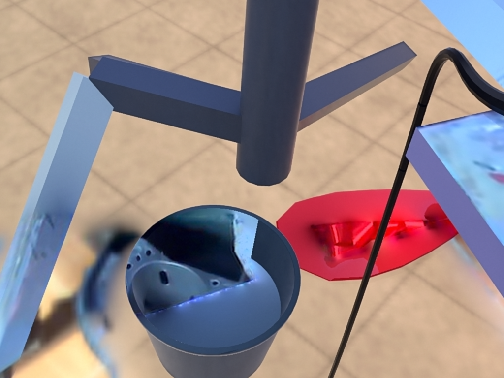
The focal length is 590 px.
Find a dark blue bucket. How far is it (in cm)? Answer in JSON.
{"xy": [212, 286], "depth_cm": 112.1}
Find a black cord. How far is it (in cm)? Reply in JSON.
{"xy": [486, 94], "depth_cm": 26.4}
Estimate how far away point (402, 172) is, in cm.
39.2
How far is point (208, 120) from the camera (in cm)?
96.8
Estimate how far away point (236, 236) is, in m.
1.15
